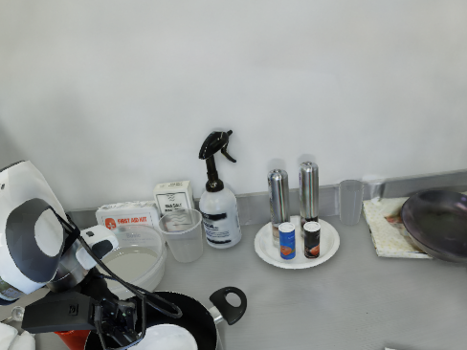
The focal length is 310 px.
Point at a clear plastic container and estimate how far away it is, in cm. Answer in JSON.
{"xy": [189, 243], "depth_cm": 75.8}
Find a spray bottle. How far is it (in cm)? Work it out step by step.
Pixel: (226, 223)
Opposite edges: (214, 131), (222, 248)
Size in the image = √((222 − 214)² + (248 − 131)²) = 117 px
Actual size ≈ 31.5 cm
Depth = focal length × actual size / size in the image = 310 × 31.5 / 117 = 83.5 cm
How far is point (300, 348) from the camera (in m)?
0.518
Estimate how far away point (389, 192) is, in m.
0.871
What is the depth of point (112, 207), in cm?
84.8
